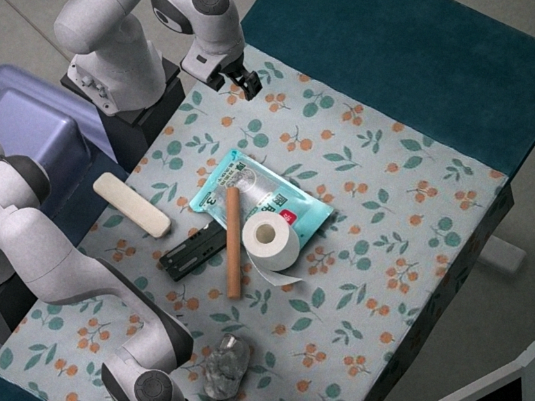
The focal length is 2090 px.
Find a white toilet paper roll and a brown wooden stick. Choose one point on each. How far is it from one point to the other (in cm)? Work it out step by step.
White toilet paper roll: at (271, 255), depth ≈ 418.4 cm
Brown wooden stick: at (232, 264), depth ≈ 428.1 cm
Difference in the image plane ≈ 8.1 cm
Depth difference = 428.1 − 418.4 = 9.7 cm
Straight-line distance = √(difference in the image plane² + depth difference²) = √(8.1² + 9.7²) = 12.6 cm
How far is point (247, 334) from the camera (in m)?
4.241
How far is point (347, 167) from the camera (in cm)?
438.5
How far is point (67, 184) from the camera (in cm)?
459.8
